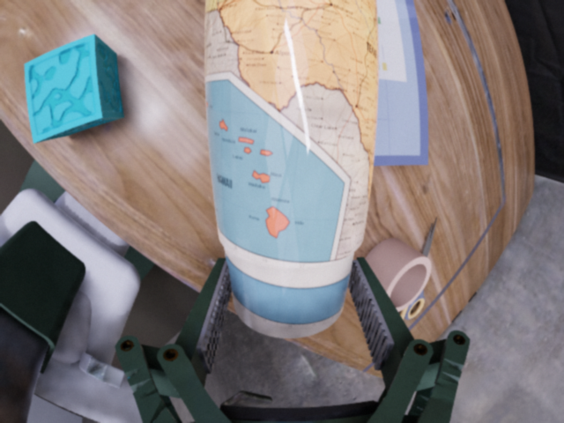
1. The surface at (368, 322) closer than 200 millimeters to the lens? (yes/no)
yes
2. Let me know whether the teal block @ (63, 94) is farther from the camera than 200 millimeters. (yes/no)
no
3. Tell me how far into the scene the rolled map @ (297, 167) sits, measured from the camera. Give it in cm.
9.5 centimeters
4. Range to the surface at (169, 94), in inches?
6.1 inches
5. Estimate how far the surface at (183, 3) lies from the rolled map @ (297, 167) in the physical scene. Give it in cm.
16.1 centimeters
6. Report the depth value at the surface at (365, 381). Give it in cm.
56.7 centimeters
